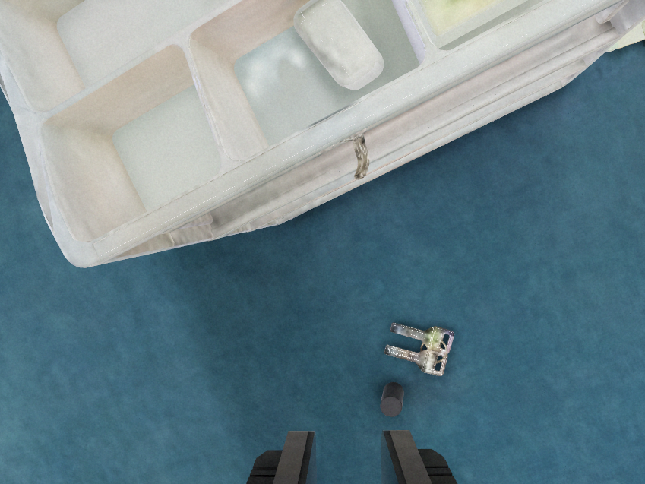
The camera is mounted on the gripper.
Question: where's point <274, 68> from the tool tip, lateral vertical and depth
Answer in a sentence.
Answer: Shift 2.6 cm to the left, 11.8 cm up and 9.1 cm forward.

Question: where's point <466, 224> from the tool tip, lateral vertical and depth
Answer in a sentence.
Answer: Shift 8.3 cm to the right, 5.8 cm up and 26.5 cm forward.

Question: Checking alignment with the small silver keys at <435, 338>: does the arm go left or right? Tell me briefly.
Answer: I'd say right.

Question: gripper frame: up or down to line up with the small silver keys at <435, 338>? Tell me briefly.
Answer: You'd move down.

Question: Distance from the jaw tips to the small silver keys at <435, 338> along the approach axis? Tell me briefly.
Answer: About 26.9 cm, forward only.

